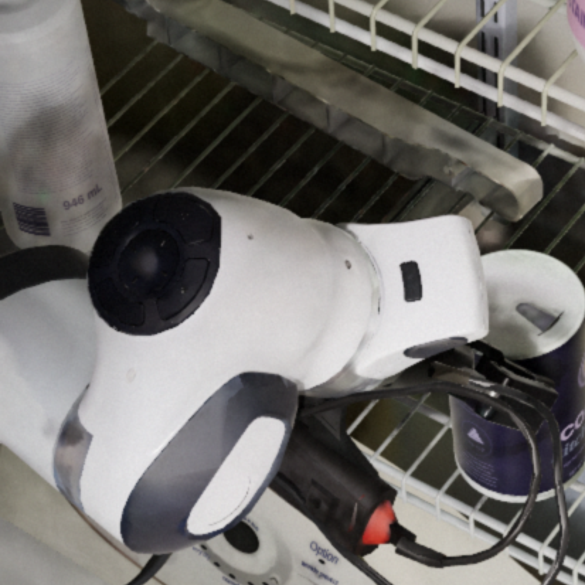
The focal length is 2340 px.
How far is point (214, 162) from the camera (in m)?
1.940
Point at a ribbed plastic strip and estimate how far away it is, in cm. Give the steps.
Pixel: (380, 108)
Opposite edges: (286, 110), (318, 51)
Size in the image = sqrt((318 - 286)^2 + (110 - 51)^2) = 67 px
True size: about 4.8 cm
Depth = focal length * true size / size in the image = 2340 * 4.8 / 67 = 167.6 cm
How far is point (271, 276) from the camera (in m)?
1.083
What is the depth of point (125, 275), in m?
1.066
